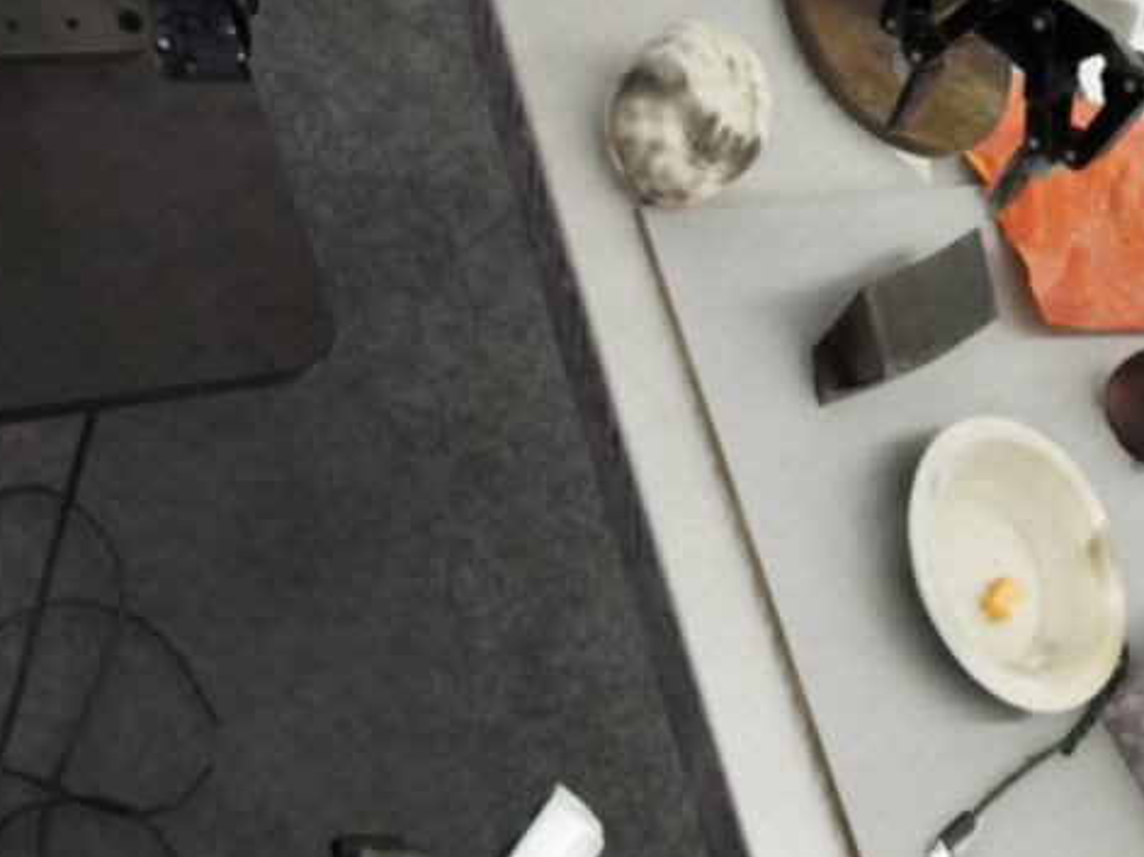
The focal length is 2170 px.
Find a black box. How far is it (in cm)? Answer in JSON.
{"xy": [899, 333], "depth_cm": 110.2}
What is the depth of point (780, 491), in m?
1.08
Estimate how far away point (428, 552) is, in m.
1.85
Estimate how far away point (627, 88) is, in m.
1.07
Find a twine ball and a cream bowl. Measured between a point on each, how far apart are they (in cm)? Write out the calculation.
Twine ball: pixel (661, 137), depth ~ 106.2 cm
Cream bowl: pixel (1035, 520), depth ~ 117.5 cm
Offset in the image plane ~ 27.8 cm
Depth offset = 117.5 - 106.2 = 11.3 cm
Total distance = sqrt(offset in the image plane**2 + depth offset**2) = sqrt(27.8**2 + 11.3**2) = 30.0 cm
